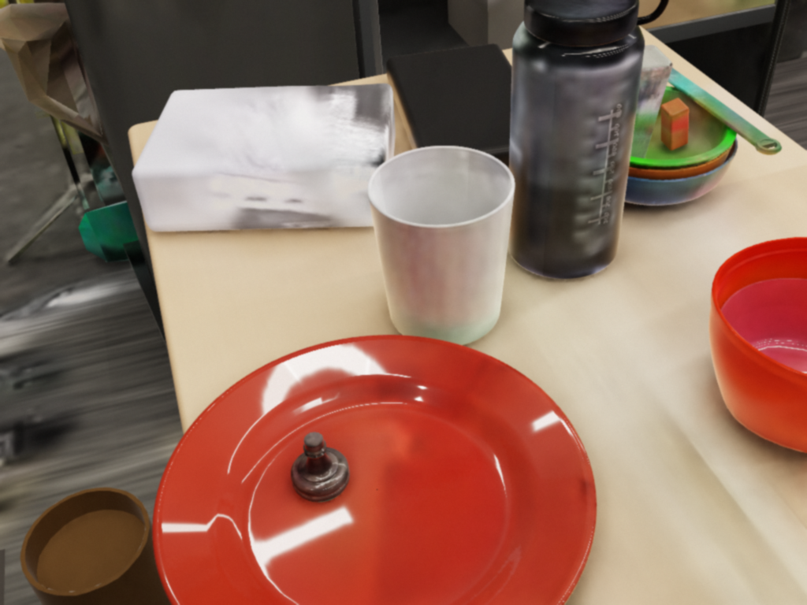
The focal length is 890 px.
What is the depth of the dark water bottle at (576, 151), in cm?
64.2
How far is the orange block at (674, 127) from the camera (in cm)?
81.7
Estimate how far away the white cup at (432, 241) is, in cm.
61.6
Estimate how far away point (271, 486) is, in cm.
55.6
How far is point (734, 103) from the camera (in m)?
0.89
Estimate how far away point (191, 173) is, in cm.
73.3
